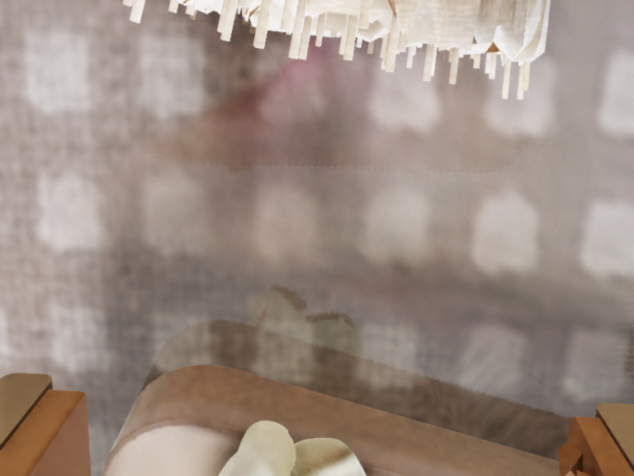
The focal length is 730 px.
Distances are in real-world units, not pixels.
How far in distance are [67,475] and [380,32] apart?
0.178 feet

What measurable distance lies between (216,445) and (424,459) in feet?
0.121

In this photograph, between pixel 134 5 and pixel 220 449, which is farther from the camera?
pixel 220 449

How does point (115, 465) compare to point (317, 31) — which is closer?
point (317, 31)

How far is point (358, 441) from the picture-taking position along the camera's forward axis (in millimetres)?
128

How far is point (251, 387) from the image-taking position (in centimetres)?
13.4

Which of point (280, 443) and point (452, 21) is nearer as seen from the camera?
point (452, 21)

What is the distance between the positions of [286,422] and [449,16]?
81 mm

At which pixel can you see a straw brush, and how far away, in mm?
(512,34), 73 mm

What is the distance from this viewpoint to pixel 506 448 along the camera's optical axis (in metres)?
0.142

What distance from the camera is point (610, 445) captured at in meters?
0.057

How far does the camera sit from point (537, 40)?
8.0 centimetres

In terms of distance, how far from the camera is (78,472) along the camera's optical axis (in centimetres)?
6.2

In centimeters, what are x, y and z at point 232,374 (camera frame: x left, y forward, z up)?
(1.6, 13.6, -2.5)

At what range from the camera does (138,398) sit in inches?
5.45

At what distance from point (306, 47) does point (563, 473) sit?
4.9 cm

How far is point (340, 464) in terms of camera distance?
0.113m

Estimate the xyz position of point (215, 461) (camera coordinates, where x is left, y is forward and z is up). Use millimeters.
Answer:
(17, 122, -37)
